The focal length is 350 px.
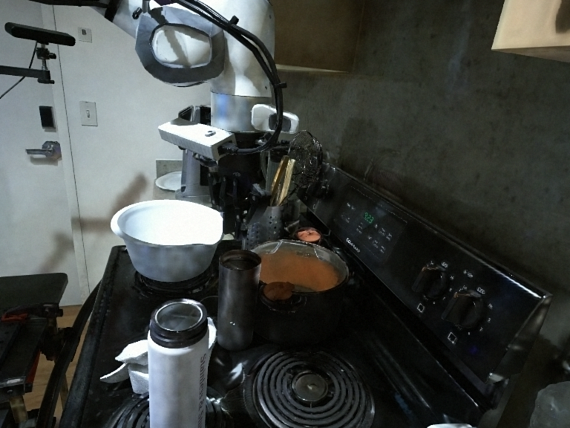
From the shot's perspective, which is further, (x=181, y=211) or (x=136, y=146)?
(x=136, y=146)

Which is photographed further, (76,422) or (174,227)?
(174,227)

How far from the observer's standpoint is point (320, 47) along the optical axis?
98.1cm

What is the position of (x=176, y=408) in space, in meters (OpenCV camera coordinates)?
(-0.132, 0.235, 0.420)

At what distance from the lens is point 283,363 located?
64.7 cm

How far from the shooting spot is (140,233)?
3.083ft

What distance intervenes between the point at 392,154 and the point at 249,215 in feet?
1.59

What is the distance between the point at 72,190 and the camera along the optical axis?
67.88 inches

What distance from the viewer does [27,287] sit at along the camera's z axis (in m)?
0.84

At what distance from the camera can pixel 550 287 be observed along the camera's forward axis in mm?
509

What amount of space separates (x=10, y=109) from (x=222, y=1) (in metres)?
1.75

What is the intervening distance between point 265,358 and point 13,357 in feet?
1.55

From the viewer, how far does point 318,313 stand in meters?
0.68

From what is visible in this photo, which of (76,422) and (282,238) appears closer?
(76,422)

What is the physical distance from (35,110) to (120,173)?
48.4 cm

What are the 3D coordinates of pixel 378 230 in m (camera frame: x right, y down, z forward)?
(0.194, 0.035, 0.722)

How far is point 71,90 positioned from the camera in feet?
5.13
